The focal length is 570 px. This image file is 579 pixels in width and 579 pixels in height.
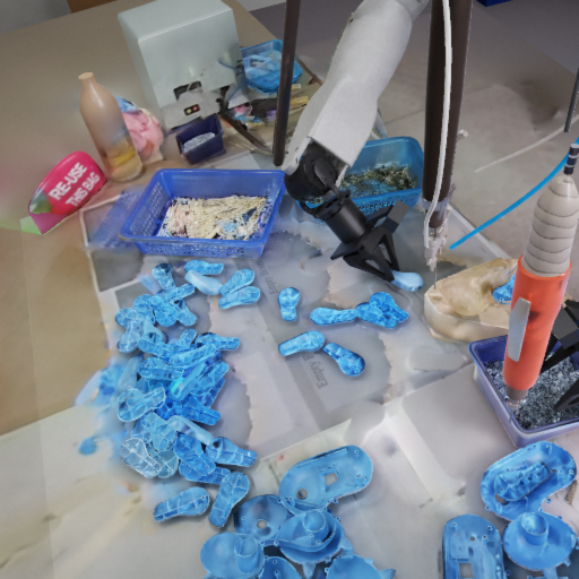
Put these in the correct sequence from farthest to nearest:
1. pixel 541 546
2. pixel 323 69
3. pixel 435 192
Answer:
pixel 323 69 > pixel 541 546 > pixel 435 192

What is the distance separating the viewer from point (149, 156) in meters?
1.357

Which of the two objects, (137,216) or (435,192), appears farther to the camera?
(137,216)

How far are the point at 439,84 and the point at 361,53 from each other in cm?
39.9

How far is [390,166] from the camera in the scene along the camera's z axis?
3.809 feet

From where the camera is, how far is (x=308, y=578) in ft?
2.084

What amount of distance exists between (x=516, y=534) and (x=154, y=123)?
1140 millimetres

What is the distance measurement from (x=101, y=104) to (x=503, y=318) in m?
0.888

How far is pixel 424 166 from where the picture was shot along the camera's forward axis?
614 mm

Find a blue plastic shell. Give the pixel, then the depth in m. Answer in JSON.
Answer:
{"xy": [302, 471], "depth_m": 0.747}

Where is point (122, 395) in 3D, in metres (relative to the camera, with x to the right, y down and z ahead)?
(-0.249, 0.158, 0.859)

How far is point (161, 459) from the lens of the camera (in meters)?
0.795

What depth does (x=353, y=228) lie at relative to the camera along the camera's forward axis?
0.913 meters

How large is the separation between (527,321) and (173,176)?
2.876ft

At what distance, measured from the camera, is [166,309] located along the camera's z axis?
0.983 meters

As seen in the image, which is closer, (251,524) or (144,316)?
(251,524)

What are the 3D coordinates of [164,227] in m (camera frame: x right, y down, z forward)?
(-0.248, -0.122, 1.140)

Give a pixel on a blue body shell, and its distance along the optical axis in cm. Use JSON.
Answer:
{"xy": [543, 541], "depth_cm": 64.7}

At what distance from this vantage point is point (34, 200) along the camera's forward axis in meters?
1.158
